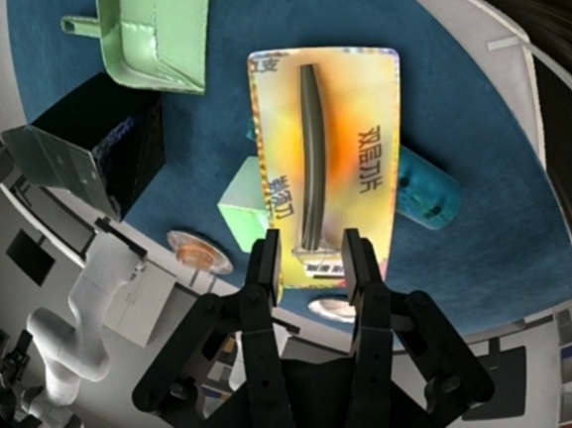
To center the gripper on the teal cylinder at pixel 434,209, go left or right?
Easy: right.

How far does the hand have to reach forward to get level with the black box at pixel 89,157?
I'd say 4.1 cm.

What lateral offset do the fingertips have to make up to be aligned with the wrapped pastry at pixel 183,258?
Maybe 20.8 cm to the left.

how far forward must the claw go to be level with the wrapped pastry at pixel 183,258
Around 16.9 cm forward.

Would a 7 cm advance of the TCP along its approach vector fall short of the light green dustpan at pixel 169,38? Return a boolean.
True

The teal cylinder at pixel 434,209: how far in front of the fingers, along the direction the hand points?
Roughly 3.9 cm ahead of the tips.

